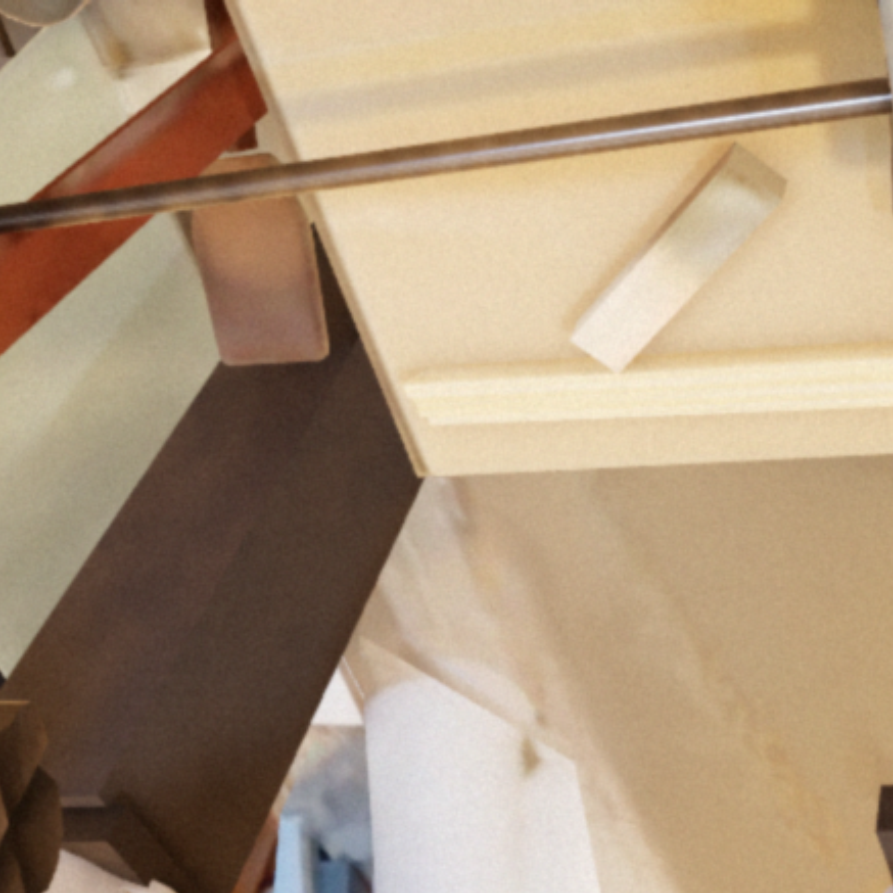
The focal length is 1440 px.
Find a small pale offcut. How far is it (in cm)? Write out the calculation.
Pixel: (677, 250)
Endpoints: (652, 236), (704, 282)
Span in the image = sqrt((704 - 652)**2 + (282 - 236)**2) = 69 px
True span ~ 2.3 cm
Depth = focal length * true span / span in the image = 1440 * 2.3 / 69 = 48.0 cm
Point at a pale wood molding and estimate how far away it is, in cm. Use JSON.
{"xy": [757, 372], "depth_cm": 49.7}
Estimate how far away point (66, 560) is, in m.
1.336
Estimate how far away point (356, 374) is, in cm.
114.5
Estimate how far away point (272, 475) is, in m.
1.042
